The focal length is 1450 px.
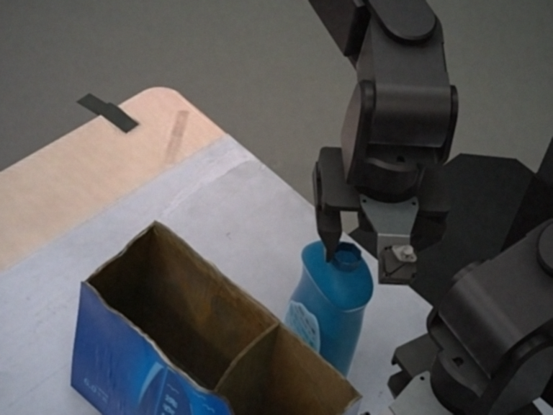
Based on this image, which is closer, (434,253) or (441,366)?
(441,366)

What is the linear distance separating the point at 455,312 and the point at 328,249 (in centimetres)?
27.2

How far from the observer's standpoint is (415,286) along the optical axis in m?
2.001

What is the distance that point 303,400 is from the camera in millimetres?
1247

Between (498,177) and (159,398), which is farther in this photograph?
(498,177)

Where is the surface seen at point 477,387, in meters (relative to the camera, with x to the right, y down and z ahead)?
(0.132, 0.118, 0.951)

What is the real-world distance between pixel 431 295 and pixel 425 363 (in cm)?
98.3

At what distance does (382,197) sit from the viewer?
1143 millimetres

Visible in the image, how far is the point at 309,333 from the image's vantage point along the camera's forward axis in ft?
4.275

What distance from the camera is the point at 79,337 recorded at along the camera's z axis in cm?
127.1

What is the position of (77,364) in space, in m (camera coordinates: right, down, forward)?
(-0.179, 0.141, 1.299)

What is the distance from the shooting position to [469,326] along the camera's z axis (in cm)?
93.2

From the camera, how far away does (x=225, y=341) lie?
1289mm

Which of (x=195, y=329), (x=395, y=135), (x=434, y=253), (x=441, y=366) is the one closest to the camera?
(x=441, y=366)

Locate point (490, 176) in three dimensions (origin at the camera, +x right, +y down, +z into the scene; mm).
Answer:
(319, -46, 2160)

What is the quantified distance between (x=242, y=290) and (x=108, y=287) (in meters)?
0.125

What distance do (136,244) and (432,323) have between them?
0.369 m

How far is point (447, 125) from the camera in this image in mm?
1087

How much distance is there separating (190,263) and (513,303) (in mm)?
409

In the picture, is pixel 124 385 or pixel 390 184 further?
pixel 124 385

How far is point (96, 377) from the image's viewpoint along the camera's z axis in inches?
50.44

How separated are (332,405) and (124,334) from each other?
184mm

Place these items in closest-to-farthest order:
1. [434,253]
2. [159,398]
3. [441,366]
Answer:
[441,366], [159,398], [434,253]
